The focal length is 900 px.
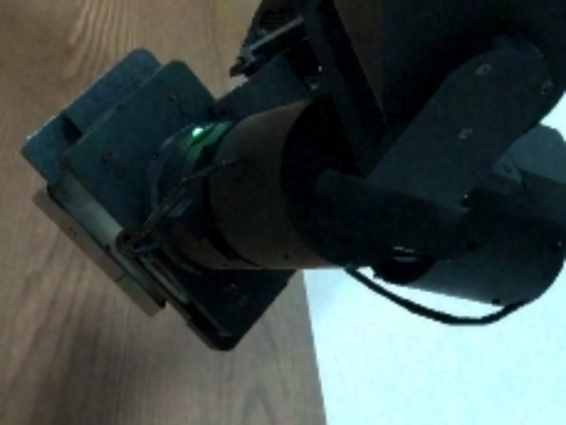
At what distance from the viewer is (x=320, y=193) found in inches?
10.80

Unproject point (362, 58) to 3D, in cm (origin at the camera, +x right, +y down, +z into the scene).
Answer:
(2.3, -4.4, 25.4)

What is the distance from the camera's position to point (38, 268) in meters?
0.623

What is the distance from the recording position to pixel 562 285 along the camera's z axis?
0.783 m

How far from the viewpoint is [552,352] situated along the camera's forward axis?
0.744 metres

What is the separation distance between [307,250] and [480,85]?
0.077m

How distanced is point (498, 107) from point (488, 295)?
0.359ft

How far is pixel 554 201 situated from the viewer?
1.031ft

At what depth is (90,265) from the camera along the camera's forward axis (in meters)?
0.676

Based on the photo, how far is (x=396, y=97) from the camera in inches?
9.45

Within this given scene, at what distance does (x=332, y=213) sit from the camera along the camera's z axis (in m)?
0.277

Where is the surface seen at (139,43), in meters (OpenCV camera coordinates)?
(-0.152, -0.183, 0.998)

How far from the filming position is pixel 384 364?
855mm

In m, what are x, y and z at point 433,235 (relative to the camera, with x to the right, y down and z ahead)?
(0.051, 0.008, 0.297)

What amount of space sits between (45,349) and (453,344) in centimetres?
38.8
